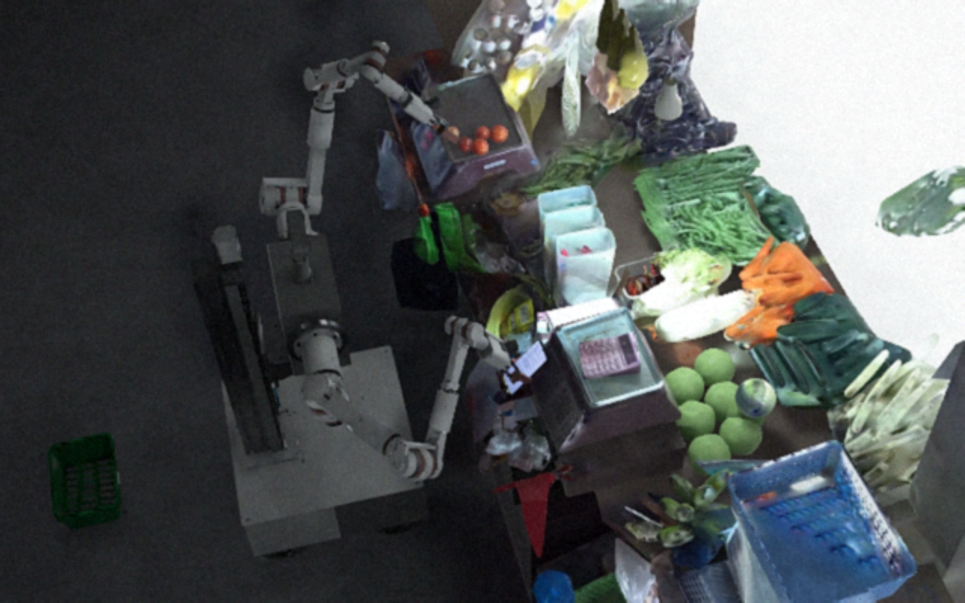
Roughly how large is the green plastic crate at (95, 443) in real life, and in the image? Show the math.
Real size ~ 30.7 cm
Endpoints: (79, 438), (89, 525)
Size in the image = sqrt((89 - 79)**2 + (525 - 438)**2) = 88 px
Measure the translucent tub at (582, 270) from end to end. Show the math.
Real size ~ 15.6 cm
Endpoints: (554, 268), (611, 268)
Size in the image = 611 - 554 = 57 px
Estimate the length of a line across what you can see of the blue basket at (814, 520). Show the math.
Real size ~ 29.8 cm
Endpoints: (759, 562), (877, 499)
Size in the image = sqrt((877 - 759)**2 + (562 - 499)**2) = 134 px
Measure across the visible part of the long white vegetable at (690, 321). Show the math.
Real size ~ 29.9 cm
Endpoints: (654, 332), (755, 303)
Size in the image = sqrt((755 - 654)**2 + (332 - 303)**2) = 105 px
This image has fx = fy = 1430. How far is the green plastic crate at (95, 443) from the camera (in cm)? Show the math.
Distance from the camera = focal length * real size / size in the image = 1430 * 30.7 / 88 = 498.9 cm
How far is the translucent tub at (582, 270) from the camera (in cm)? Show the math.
Distance from the camera = focal length * real size / size in the image = 1430 * 15.6 / 57 = 391.4 cm
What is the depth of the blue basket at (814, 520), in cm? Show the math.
Distance from the camera = focal length * real size / size in the image = 1430 * 29.8 / 134 = 318.0 cm
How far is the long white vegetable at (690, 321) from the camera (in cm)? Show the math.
Distance from the camera = focal length * real size / size in the image = 1430 * 29.9 / 105 = 407.2 cm
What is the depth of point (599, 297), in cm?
403.8
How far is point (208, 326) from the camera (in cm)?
393.5
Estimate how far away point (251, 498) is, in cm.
437.7
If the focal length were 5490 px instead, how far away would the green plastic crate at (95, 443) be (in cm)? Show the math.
Distance from the camera = focal length * real size / size in the image = 5490 * 30.7 / 88 = 1915.3 cm
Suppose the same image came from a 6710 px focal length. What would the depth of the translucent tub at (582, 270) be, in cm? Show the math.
Distance from the camera = focal length * real size / size in the image = 6710 * 15.6 / 57 = 1836.4 cm
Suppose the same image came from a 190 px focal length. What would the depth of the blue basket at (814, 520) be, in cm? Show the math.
Distance from the camera = focal length * real size / size in the image = 190 * 29.8 / 134 = 42.3 cm
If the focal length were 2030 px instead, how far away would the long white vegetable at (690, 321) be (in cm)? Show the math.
Distance from the camera = focal length * real size / size in the image = 2030 * 29.9 / 105 = 578.1 cm
